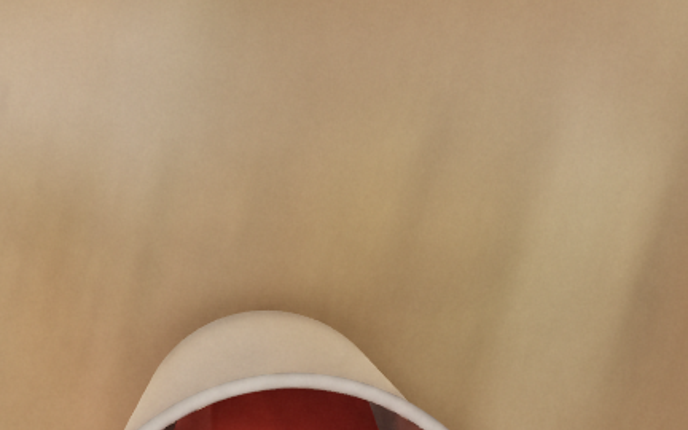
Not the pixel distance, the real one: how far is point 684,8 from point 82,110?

13.0 centimetres

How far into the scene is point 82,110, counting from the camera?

32.8 centimetres

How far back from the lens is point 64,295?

33.5 centimetres

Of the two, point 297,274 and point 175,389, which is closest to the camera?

Point 175,389

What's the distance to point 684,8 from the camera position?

33.6 centimetres

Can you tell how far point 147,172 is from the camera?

33.2 centimetres

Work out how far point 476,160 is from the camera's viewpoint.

33.8 centimetres

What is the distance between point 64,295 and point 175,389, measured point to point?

6.7 centimetres

